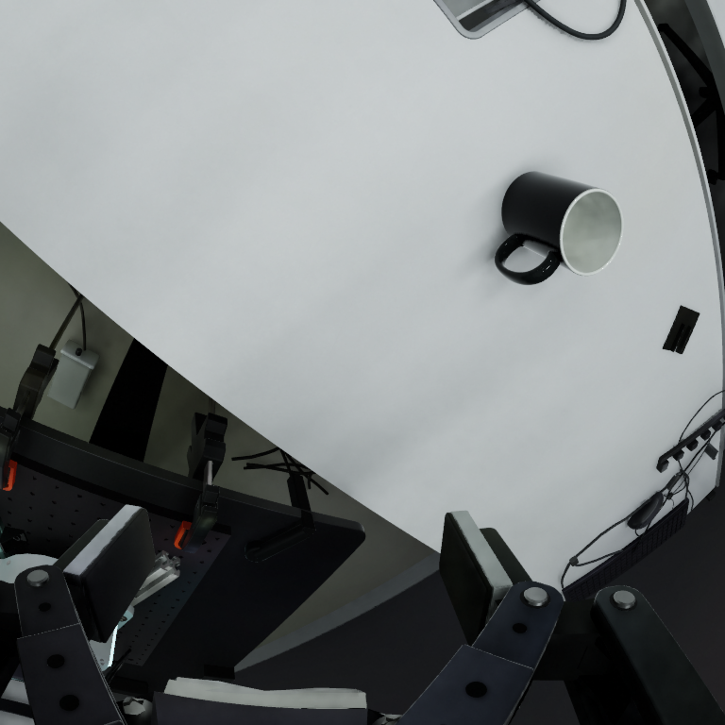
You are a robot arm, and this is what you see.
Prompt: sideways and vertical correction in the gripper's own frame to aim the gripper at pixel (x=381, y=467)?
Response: 0.078 meters right, then 0.154 meters down

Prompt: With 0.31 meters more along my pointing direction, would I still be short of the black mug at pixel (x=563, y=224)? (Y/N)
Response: N

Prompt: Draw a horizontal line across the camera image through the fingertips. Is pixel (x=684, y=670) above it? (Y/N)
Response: N

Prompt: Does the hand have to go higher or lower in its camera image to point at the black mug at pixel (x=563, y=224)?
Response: up

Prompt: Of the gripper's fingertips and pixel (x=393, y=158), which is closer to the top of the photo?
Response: pixel (x=393, y=158)

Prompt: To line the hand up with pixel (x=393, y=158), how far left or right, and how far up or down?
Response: 0.068 meters right, then 0.190 meters up

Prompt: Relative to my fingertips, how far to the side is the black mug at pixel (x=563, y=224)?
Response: 0.203 meters right

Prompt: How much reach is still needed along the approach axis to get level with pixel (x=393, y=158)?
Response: 0.259 meters

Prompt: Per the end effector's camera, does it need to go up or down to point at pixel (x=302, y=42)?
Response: up

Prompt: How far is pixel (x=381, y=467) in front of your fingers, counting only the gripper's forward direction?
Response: 0.392 meters

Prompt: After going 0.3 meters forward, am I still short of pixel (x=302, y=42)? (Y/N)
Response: N

